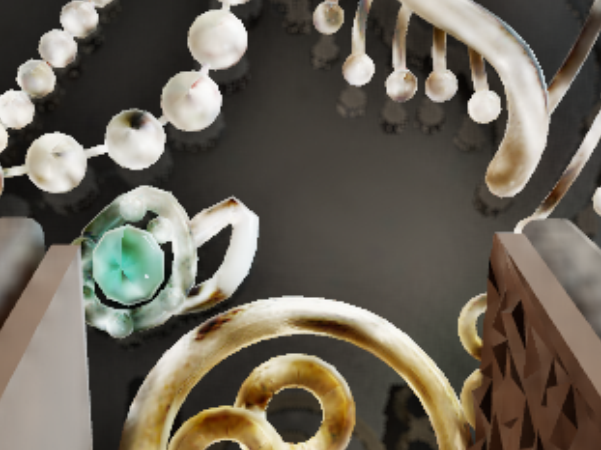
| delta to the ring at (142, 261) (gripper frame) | 0.01 metres left; 0.00 metres up; 0.03 metres forward. |
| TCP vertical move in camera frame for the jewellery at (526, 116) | Up. |
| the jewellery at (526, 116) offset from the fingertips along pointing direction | 0.04 metres. |
